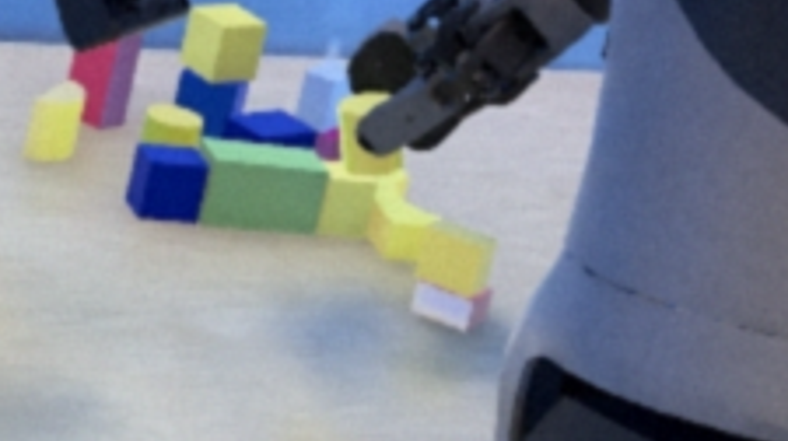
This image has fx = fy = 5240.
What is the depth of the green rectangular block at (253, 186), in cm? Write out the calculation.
Real size ≈ 6.1 cm
Endpoints: (206, 182), (325, 193)
Size in the image = √((325 - 206)² + (193 - 182)²) = 120 px
Distance = focal length · real size / size in the image = 5240 · 6.1 / 120 = 266.4 cm
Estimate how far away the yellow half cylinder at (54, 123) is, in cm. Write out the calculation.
Real size ≈ 4.1 cm
Endpoints: (46, 160), (64, 81)
Size in the image = √((64 - 46)² + (160 - 81)²) = 81 px
Distance = focal length · real size / size in the image = 5240 · 4.1 / 81 = 265.2 cm
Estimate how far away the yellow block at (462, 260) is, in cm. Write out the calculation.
Real size ≈ 3.5 cm
Endpoints: (420, 244), (490, 271)
Size in the image = √((490 - 420)² + (271 - 244)²) = 75 px
Distance = focal length · real size / size in the image = 5240 · 3.5 / 75 = 244.5 cm
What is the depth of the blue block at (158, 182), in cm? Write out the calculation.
Real size ≈ 3.7 cm
Endpoints: (129, 179), (206, 188)
Size in the image = √((206 - 129)² + (188 - 179)²) = 78 px
Distance = focal length · real size / size in the image = 5240 · 3.7 / 78 = 248.6 cm
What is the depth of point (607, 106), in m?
2.023
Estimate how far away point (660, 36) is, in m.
1.980
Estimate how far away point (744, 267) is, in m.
1.959
